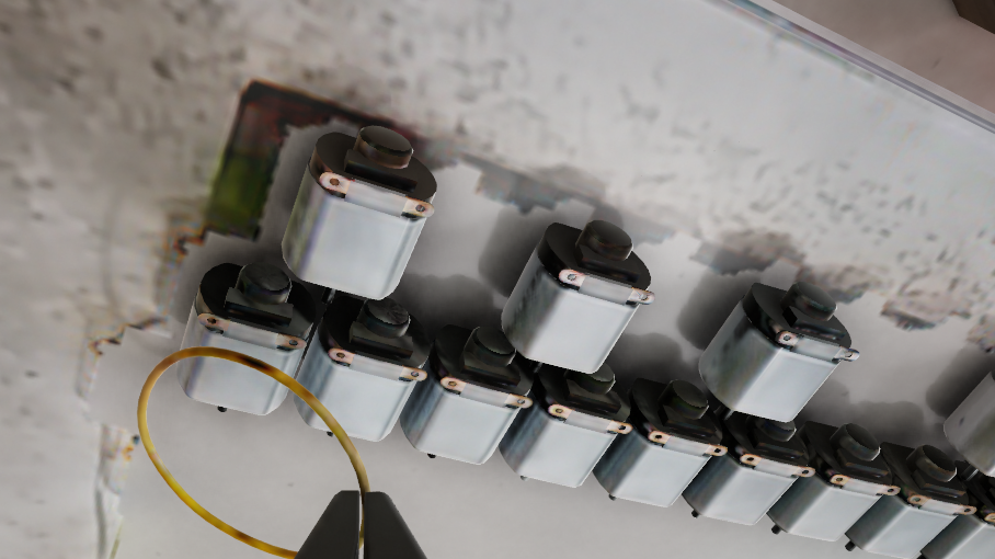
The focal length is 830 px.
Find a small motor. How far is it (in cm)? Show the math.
Position in the image: (793, 358)
Edges: (721, 401), (830, 297)
Apparent span = sqrt((830 - 721)**2 + (401 - 297)**2) = 151 px
True span ~ 2.5 cm
Depth = focal length * true span / apparent span = 830 * 2.5 / 151 = 13.7 cm
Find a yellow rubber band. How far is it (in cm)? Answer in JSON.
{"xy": [155, 457], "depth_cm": 13.4}
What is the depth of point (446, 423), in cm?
14.3
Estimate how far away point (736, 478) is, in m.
0.156
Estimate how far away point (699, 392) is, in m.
0.154
